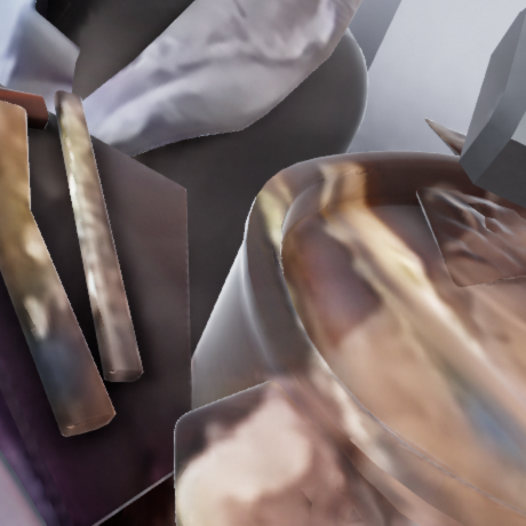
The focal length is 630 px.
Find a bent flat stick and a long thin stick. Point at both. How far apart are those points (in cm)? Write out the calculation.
Bent flat stick: pixel (20, 249), depth: about 23.2 cm
Long thin stick: pixel (106, 283), depth: about 25.1 cm
Difference in the image plane: about 3.1 cm
Depth difference = 25.1 - 23.2 = 1.9 cm
Total distance = sqrt(difference in the image plane^2 + depth difference^2) = sqrt(3.1^2 + 1.9^2) = 3.6 cm
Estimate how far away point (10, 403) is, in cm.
21.3
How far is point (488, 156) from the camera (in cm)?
15.8
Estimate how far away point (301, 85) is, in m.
0.582
